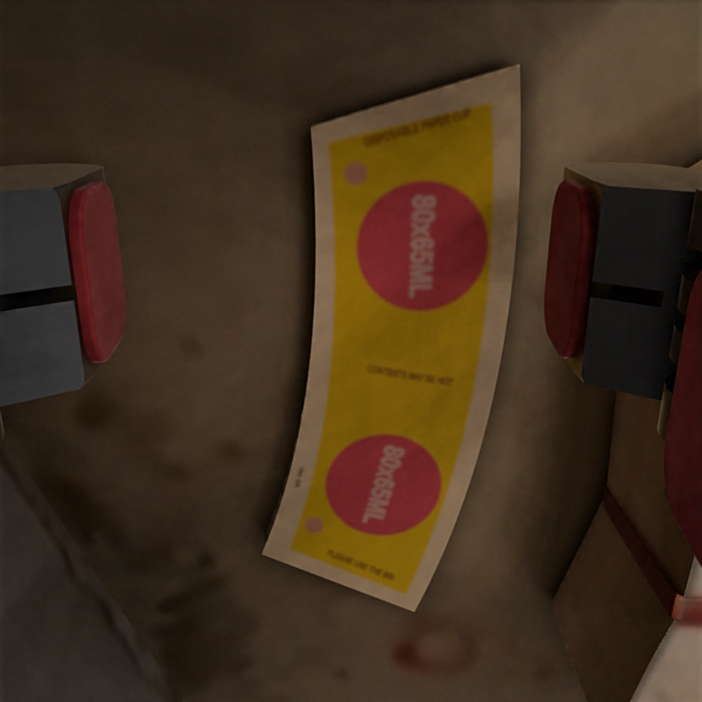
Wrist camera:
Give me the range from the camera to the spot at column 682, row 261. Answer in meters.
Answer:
0.123 m
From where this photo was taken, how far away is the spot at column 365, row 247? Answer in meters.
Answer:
0.200 m
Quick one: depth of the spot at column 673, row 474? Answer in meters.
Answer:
0.092 m
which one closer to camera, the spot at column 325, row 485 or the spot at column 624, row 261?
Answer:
the spot at column 624, row 261
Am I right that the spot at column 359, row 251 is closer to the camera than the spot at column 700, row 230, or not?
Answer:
no
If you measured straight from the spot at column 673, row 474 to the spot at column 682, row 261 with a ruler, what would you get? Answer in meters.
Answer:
0.046 m
